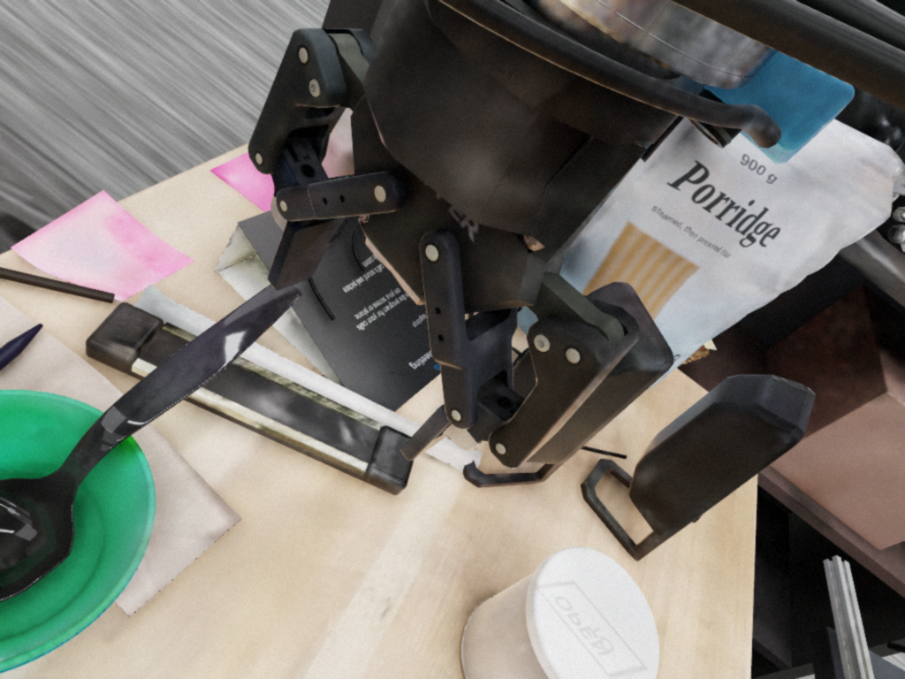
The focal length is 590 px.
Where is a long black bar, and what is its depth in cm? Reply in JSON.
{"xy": [323, 438], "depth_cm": 38.1}
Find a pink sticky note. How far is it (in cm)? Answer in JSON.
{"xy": [105, 238], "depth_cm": 40.7}
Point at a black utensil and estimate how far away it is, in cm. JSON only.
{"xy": [40, 509], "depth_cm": 28.3}
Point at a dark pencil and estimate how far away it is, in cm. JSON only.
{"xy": [16, 277], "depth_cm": 35.8}
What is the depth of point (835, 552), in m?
1.307
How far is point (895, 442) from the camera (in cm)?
89.4
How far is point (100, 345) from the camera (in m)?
0.347
